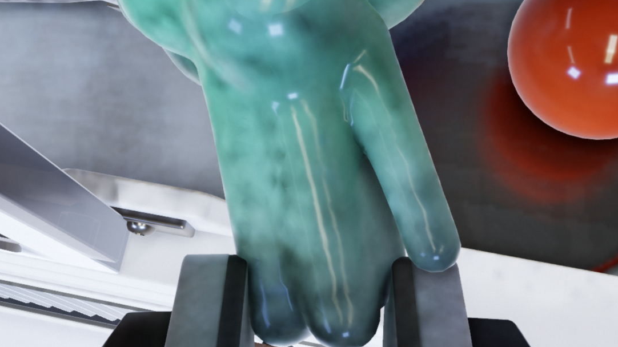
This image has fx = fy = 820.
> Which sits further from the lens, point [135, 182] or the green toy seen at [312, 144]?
point [135, 182]
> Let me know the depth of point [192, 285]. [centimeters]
7.7cm
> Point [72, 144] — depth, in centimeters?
19.9cm
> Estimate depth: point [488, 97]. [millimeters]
191mm
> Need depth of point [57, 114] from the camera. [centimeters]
20.2cm
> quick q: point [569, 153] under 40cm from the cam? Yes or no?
yes
